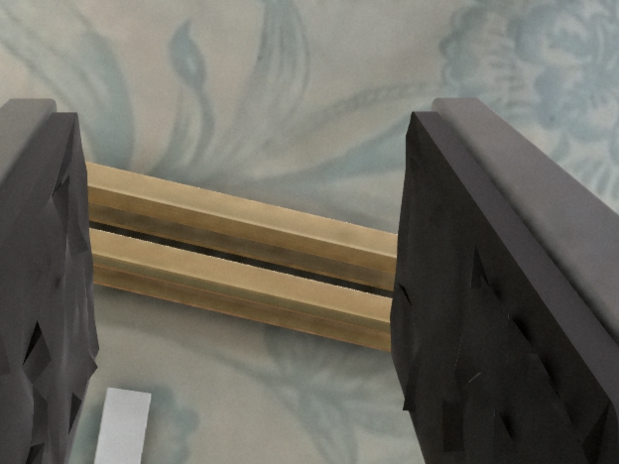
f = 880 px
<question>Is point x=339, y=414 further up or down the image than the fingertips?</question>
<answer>down</answer>
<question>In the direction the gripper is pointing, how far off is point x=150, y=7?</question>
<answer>165 mm</answer>
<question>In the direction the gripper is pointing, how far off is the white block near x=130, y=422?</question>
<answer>96 mm</answer>
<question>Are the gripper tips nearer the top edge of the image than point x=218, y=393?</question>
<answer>yes</answer>
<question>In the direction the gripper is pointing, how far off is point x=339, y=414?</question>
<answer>104 mm</answer>
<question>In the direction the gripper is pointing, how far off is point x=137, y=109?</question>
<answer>148 mm</answer>
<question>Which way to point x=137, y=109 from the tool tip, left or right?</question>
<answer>left</answer>
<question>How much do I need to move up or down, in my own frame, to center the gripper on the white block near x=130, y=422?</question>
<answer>down 90 mm</answer>
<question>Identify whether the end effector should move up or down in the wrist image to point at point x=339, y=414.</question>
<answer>down</answer>
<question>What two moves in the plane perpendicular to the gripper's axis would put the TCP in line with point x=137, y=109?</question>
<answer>left 25 mm and down 30 mm</answer>
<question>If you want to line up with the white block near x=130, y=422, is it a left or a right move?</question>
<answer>left</answer>
